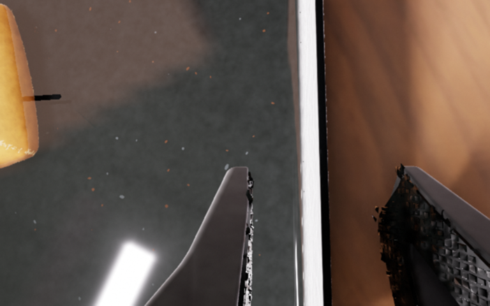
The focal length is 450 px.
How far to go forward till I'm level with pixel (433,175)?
Pixel (433,175) is 1.1 in ahead.
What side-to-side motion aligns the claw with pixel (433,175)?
Something like 1.6 in right.
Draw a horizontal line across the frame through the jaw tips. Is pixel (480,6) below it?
No.
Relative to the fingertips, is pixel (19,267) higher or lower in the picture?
Pixel (19,267) is lower in the picture.
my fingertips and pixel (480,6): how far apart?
Around 3.5 in, I'd say.
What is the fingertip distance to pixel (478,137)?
Pixel (478,137) is 2.6 in away.
